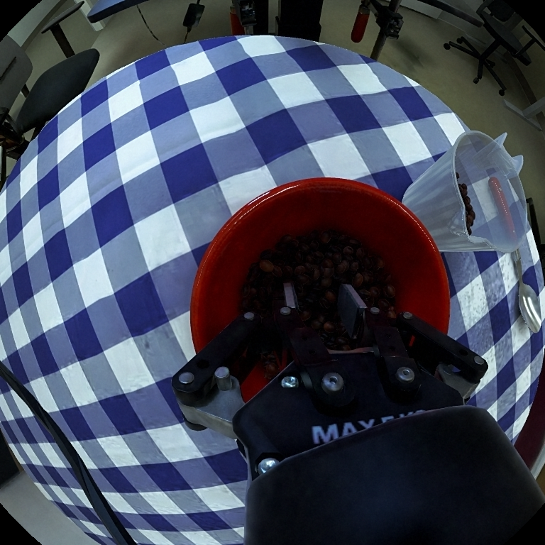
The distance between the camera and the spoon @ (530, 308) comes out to 0.180 meters.
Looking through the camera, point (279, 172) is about 0.187 meters away.
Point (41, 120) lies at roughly 0.537 meters from the camera.
